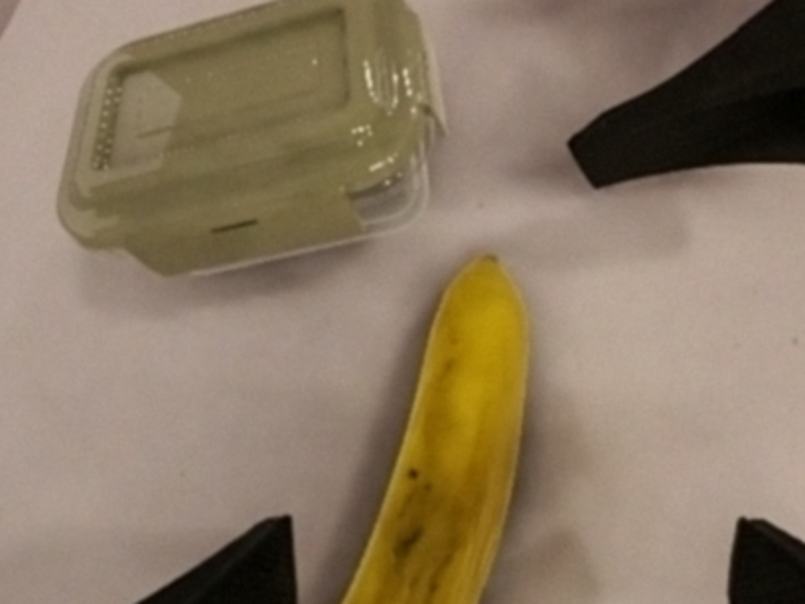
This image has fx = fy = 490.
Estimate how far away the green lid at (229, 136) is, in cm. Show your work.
True size ≈ 13.9 cm
Edges: (61, 179), (439, 84)
Size in the image = √((439 − 61)² + (179 − 84)²) = 390 px
Distance from the camera = focal length × true size / size in the image = 490 × 13.9 / 390 = 17.5 cm
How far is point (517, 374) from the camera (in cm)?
16.1
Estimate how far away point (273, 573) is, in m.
0.102
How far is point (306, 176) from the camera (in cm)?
16.0
